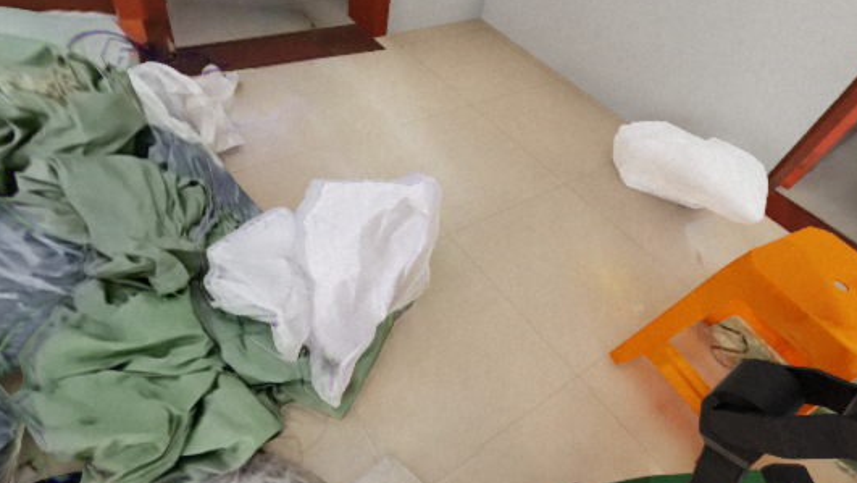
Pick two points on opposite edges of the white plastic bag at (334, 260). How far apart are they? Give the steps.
Actual size ≈ 47.6 cm
Endpoints: (271, 329), (416, 172)
Apparent size = sqrt((416 - 271)^2 + (329 - 172)^2) = 214 px
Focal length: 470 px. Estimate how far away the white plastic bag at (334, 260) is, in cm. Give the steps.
Depth = focal length * actual size / apparent size = 470 * 47.6 / 214 = 104.5 cm
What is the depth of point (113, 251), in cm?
108.9
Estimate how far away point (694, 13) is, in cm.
181.8
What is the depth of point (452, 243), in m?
1.546
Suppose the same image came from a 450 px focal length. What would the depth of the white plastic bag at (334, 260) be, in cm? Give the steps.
Depth = focal length * actual size / apparent size = 450 * 47.6 / 214 = 100.1 cm
